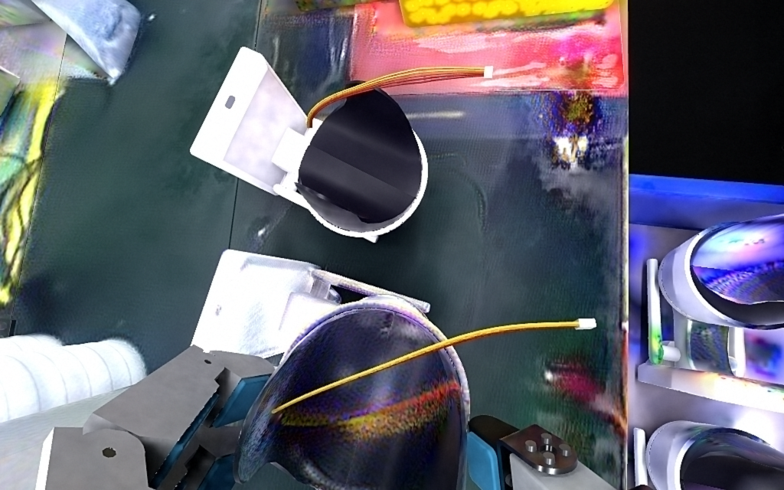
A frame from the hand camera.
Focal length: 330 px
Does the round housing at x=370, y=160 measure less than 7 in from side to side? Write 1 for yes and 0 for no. 1
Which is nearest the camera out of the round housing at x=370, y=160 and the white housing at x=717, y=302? The round housing.
